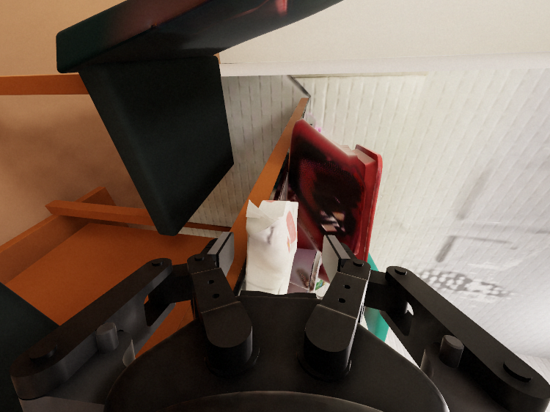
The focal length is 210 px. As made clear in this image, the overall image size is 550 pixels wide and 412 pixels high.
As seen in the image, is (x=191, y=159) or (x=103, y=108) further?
(x=191, y=159)

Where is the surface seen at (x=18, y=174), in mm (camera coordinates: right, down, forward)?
(-729, -91, 605)

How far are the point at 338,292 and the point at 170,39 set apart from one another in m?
0.476

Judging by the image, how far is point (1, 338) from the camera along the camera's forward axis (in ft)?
0.881

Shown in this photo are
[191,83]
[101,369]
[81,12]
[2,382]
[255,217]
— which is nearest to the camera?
[101,369]

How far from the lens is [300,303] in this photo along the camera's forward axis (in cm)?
8.0

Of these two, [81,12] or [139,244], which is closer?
[139,244]

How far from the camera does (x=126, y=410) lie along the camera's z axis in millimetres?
46

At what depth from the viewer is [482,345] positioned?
6.3 centimetres

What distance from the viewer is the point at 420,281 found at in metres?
0.095

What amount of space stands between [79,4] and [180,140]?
0.654 metres

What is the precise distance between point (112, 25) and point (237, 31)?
264 mm

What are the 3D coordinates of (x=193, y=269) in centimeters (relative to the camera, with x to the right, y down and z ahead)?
(-3.8, 2.9, 9.9)

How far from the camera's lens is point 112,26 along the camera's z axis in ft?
1.013

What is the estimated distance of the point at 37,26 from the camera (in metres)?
0.614

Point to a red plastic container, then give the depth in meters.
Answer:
(368, 171), 0.279 meters

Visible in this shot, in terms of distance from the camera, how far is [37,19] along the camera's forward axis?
614 millimetres
